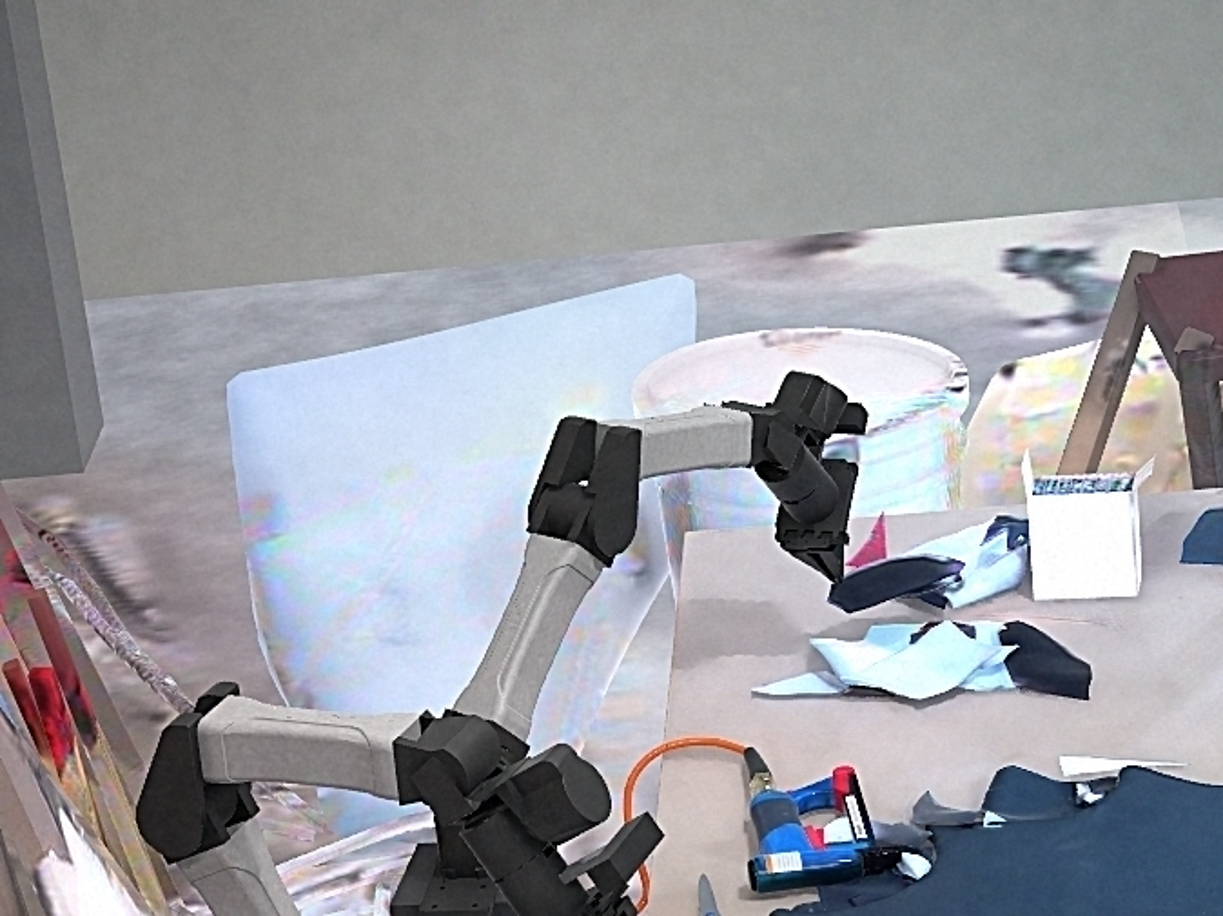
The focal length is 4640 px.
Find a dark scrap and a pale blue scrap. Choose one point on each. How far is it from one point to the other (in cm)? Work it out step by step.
Dark scrap: at (853, 592), depth ≈ 487.6 cm
Pale blue scrap: at (920, 677), depth ≈ 480.0 cm
Offset across the image ≈ 11.2 cm
Depth offset = 487.6 − 480.0 = 7.6 cm
Total distance = √(offset across the image² + depth offset²) = √(11.2² + 7.6²) = 13.5 cm
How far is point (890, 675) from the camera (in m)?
4.811
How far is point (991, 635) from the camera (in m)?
4.879
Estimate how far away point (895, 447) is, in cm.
607.2
